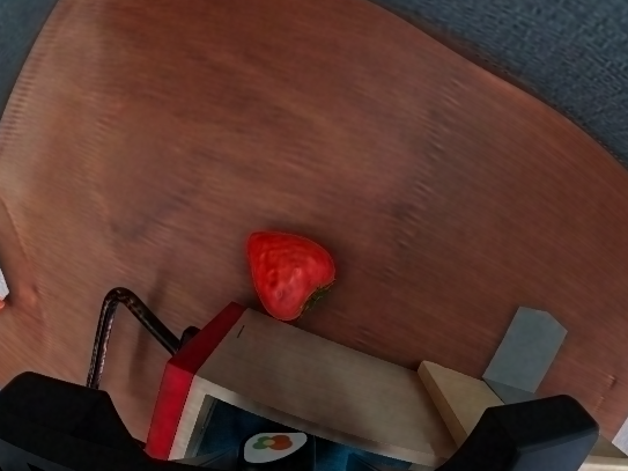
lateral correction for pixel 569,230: right
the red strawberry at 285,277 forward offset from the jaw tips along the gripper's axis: 1.5 inches
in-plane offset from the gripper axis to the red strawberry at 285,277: 0.1 inches left / 2.9 inches up
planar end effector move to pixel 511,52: 5.0 inches right / 7.7 inches up
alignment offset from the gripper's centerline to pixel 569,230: 7.0 inches right / 3.5 inches up
